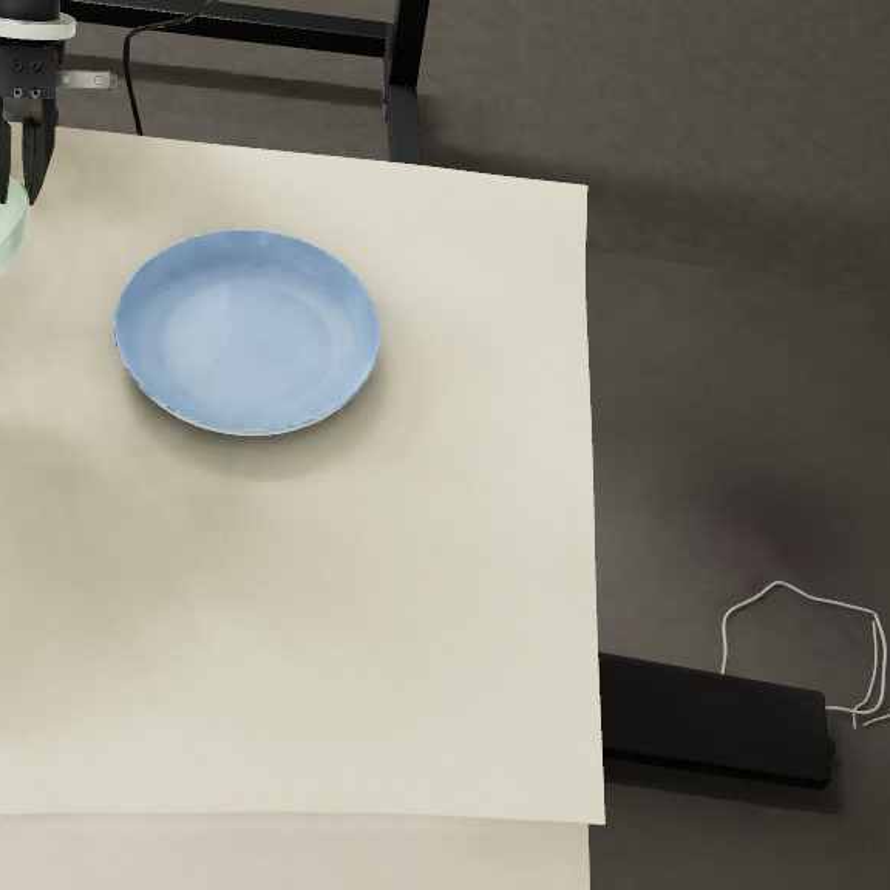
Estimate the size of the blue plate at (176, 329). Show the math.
Actual span ≈ 19.1 cm
Edges: (114, 332), (379, 332)
Apparent span = 379 - 114 = 265 px
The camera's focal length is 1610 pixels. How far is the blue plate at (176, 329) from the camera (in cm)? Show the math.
Distance from the camera = focal length · actual span / apparent span = 1610 · 19.1 / 265 = 116.0 cm
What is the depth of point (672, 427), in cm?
224.3
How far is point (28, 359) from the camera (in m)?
1.152
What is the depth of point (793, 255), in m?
2.490
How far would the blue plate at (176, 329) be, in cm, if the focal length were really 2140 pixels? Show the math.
Distance from the camera = focal length · actual span / apparent span = 2140 · 19.1 / 265 = 154.2 cm
